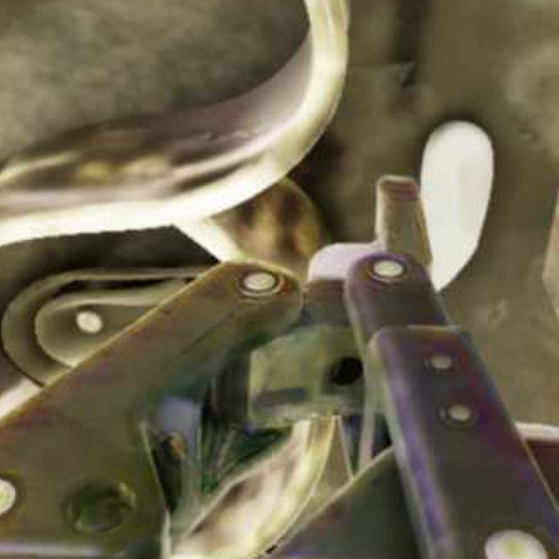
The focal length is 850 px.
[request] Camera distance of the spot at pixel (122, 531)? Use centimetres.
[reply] I'd say 8 centimetres.
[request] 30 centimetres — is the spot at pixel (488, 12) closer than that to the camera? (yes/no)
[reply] Yes
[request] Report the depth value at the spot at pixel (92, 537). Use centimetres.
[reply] Roughly 8 centimetres from the viewpoint.
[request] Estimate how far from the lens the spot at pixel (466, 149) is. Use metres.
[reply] Roughly 0.18 metres from the viewpoint.
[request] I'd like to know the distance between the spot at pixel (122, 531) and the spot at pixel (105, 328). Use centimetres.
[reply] ~15 centimetres
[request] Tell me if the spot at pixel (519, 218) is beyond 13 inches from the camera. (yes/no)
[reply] No
